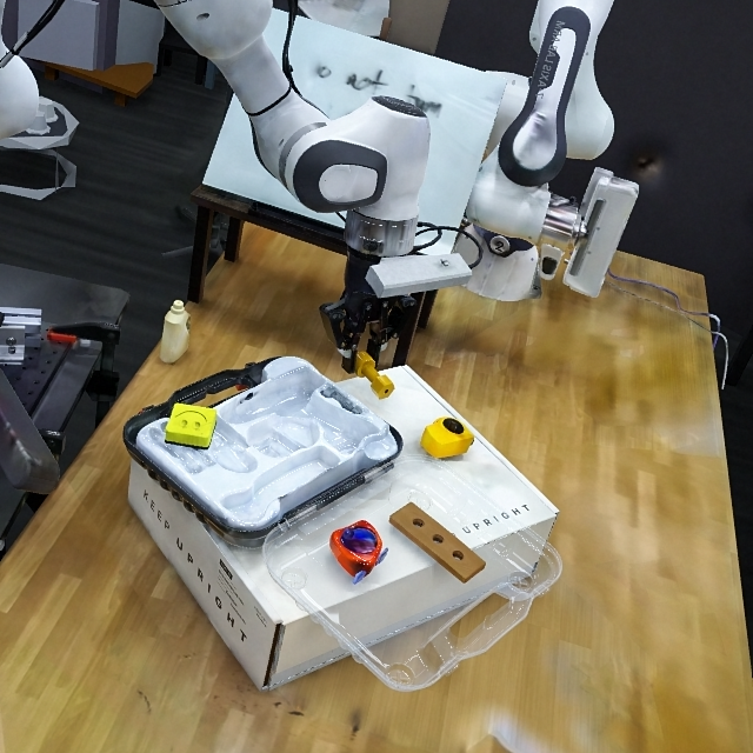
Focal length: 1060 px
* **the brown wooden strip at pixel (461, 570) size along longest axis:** 12 cm
